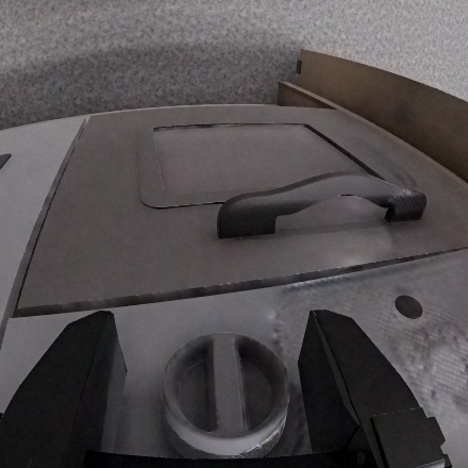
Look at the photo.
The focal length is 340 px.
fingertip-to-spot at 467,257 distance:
17.2 centimeters
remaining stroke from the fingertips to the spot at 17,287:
4.9 centimeters
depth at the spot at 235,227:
16.5 centimeters
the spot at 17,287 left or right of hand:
left
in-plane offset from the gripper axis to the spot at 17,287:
left: 9.5 centimeters, then down: 1.9 centimeters
